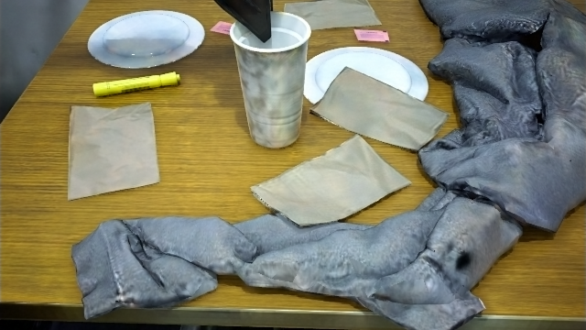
1. Give me the range from the camera to the point at (400,307).
0.460 m
2. Measure how far the cup at (274,119) and the yellow marker at (103,90) are from each other.
0.272 m
3. does the gray cloth at (160,259) exceed 0.3 m in distance from the camera
Yes or no?
yes
4. What distance is the point at (72,160) from the camera at?
0.625 m
